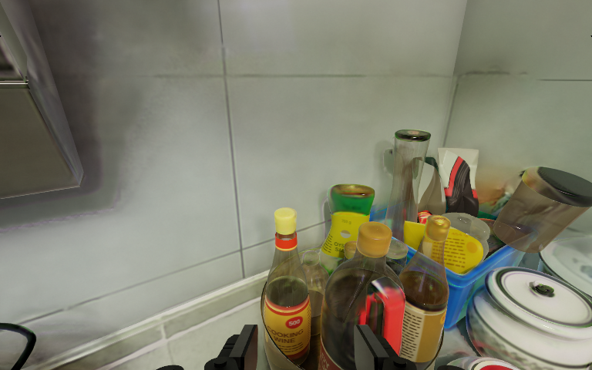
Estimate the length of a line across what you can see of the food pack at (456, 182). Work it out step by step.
Actual size: about 7.1 cm
Edge pixels: (442, 182), (474, 182)
Apparent size = 474 - 442 = 32 px
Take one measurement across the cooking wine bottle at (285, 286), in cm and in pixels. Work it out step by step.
Actual size: about 5.6 cm
Edge pixels: (266, 286), (307, 286)
Apparent size = 307 - 266 = 41 px
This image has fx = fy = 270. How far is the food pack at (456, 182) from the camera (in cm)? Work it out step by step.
Distance from the camera = focal length * actual size / apparent size = 270 * 7.1 / 32 = 59.9 cm
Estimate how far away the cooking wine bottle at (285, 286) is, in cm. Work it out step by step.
Distance from the camera = focal length * actual size / apparent size = 270 * 5.6 / 41 = 36.9 cm
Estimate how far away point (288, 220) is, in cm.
33.1
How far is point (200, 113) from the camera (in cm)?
39.1
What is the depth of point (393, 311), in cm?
27.4
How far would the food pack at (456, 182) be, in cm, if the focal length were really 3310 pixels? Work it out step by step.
Distance from the camera = focal length * actual size / apparent size = 3310 * 7.1 / 32 = 734.4 cm
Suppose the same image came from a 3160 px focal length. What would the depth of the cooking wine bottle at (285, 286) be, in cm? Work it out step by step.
Distance from the camera = focal length * actual size / apparent size = 3160 * 5.6 / 41 = 431.6 cm
